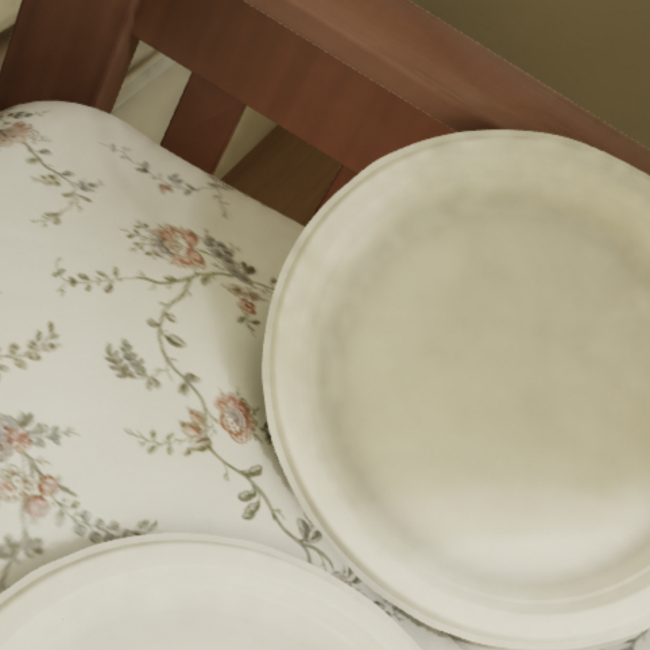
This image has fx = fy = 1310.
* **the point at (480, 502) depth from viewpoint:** 622 mm
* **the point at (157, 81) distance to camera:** 1395 mm
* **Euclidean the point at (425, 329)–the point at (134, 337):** 141 mm
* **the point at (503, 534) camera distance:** 620 mm
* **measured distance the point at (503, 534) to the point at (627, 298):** 138 mm
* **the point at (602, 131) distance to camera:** 706 mm
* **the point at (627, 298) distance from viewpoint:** 659 mm
